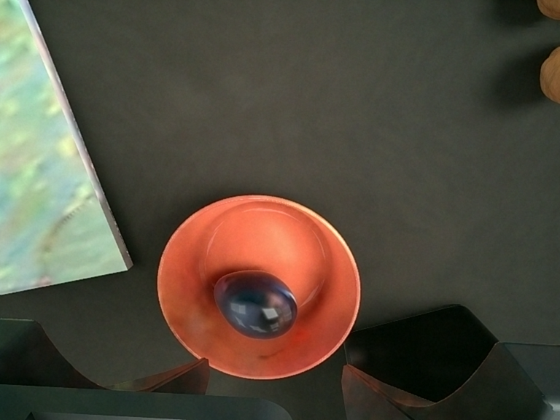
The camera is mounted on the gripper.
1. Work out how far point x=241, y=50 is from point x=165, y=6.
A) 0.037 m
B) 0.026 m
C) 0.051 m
C) 0.051 m
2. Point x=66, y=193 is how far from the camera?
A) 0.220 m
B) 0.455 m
A) 0.220 m
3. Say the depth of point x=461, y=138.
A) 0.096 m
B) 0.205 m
B) 0.205 m
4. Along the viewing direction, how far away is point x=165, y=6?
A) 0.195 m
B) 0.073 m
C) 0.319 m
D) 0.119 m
A) 0.195 m
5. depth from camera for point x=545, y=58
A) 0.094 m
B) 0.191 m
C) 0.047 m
B) 0.191 m
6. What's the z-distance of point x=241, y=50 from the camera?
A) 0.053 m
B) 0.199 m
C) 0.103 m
B) 0.199 m
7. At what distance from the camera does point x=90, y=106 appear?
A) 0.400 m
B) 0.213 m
B) 0.213 m
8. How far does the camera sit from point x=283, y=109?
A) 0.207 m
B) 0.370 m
A) 0.207 m
